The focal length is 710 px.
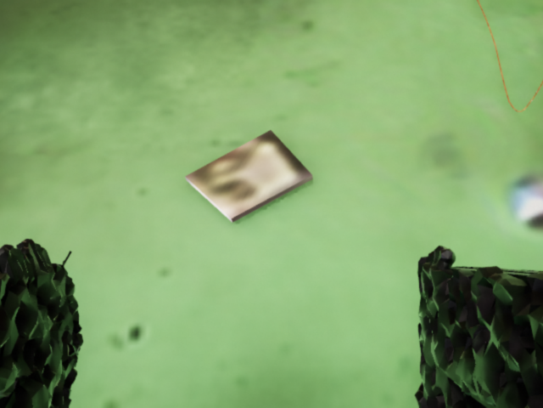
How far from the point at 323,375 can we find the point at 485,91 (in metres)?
0.088

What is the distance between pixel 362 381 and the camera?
132mm

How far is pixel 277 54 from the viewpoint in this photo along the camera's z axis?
7.36 inches

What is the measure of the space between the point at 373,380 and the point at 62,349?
2.49 inches

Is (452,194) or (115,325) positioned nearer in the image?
(115,325)

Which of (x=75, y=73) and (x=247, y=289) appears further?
(x=75, y=73)

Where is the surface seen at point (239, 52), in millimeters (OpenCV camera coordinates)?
(-8, -40, 187)

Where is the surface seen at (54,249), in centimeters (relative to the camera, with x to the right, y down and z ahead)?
(-4.6, 1.0, 15.0)

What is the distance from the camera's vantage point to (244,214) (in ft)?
0.503

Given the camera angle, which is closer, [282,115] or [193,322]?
[193,322]

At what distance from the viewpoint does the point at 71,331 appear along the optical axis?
9.5 cm

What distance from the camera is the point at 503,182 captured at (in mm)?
161

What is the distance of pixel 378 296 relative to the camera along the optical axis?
5.63 inches

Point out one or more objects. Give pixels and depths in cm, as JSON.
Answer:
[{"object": "small rectangular plate", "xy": [242, 178], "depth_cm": 15.8}]

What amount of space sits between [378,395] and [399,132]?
6.7 centimetres

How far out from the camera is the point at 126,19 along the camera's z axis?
19.5 centimetres

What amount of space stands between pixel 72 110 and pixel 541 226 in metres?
0.113

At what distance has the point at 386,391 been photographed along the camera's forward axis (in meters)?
0.131
